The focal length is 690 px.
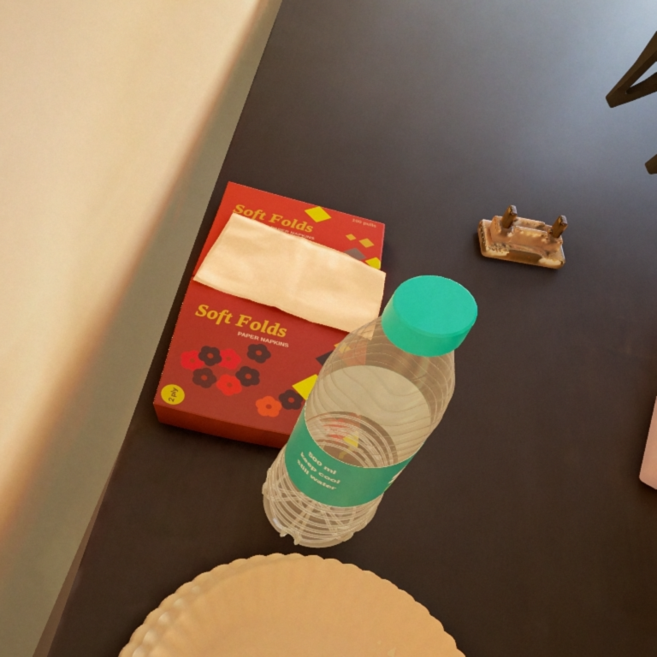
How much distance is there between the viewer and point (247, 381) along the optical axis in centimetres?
45.0

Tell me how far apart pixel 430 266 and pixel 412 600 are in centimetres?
28.8

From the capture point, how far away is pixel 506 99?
2.476 feet

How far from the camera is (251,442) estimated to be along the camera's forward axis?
44.8 cm

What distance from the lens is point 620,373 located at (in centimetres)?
55.7

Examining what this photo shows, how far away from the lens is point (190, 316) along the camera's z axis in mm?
466

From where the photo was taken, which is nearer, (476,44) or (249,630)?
(249,630)

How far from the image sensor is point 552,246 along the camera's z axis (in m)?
0.60

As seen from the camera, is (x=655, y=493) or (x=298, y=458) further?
(x=655, y=493)

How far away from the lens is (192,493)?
0.42 metres

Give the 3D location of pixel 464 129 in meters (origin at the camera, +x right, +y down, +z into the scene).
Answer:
(0.140, -0.204, 0.705)

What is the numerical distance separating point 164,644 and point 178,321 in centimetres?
20.1

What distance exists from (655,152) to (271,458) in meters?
0.58

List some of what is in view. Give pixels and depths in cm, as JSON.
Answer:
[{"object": "clear bottle", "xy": [351, 465], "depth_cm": 32.2}, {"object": "fuse carrier", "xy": [506, 230], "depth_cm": 59.0}, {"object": "cream tissue", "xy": [261, 255], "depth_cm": 51.0}]

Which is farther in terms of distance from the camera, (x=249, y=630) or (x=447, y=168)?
(x=447, y=168)

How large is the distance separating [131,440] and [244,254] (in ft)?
0.52

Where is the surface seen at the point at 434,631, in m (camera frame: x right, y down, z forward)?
(0.057, 0.164, 0.371)

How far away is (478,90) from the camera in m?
0.75
